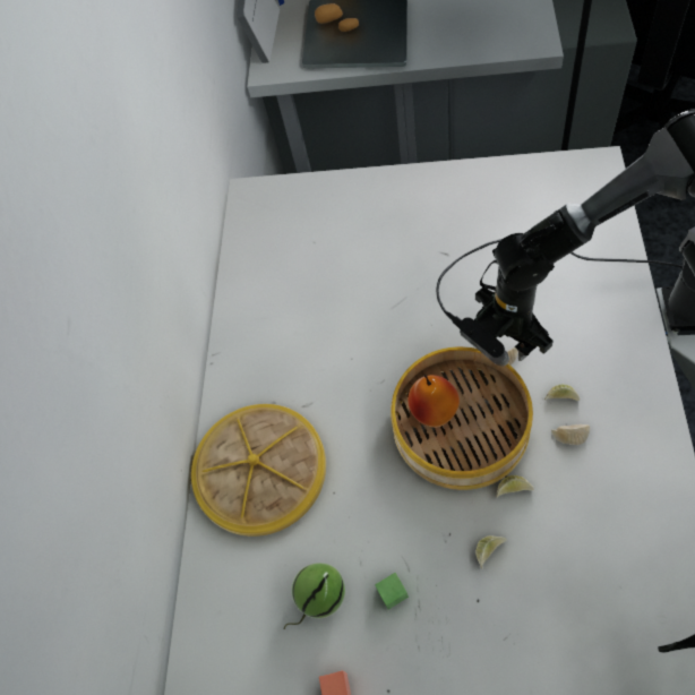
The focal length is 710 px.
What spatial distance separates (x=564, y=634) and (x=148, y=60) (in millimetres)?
1037

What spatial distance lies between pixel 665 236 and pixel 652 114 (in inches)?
16.86

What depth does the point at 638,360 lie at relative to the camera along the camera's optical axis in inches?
46.24

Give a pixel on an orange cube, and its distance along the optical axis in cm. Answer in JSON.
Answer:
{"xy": [331, 683], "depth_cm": 96.1}

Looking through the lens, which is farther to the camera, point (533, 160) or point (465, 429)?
point (533, 160)

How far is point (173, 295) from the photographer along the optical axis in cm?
114.6

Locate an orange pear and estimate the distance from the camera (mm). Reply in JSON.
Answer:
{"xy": [439, 393], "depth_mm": 1076}

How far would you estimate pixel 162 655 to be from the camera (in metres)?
1.024

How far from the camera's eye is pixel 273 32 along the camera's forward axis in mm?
1730

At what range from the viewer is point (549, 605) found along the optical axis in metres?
1.007

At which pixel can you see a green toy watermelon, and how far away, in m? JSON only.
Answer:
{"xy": [325, 589], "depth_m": 0.987}

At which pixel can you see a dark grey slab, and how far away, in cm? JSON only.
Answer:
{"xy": [325, 51], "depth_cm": 166.9}

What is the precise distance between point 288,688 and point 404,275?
716mm

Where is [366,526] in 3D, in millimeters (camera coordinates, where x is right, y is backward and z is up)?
(29, -1097, -276)

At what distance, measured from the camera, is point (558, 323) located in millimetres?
1228

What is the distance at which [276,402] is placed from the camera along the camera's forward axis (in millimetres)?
1224

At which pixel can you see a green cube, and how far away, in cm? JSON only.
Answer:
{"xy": [387, 588], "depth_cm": 101.5}

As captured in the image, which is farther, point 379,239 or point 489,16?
point 489,16

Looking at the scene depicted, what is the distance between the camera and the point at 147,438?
1014 millimetres

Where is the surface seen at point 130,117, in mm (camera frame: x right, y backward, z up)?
(-307, -1015, 326)

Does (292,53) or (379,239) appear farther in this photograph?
(292,53)

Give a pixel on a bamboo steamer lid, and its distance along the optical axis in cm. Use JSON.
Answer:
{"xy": [258, 445], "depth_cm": 115.2}

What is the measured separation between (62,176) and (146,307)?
260mm
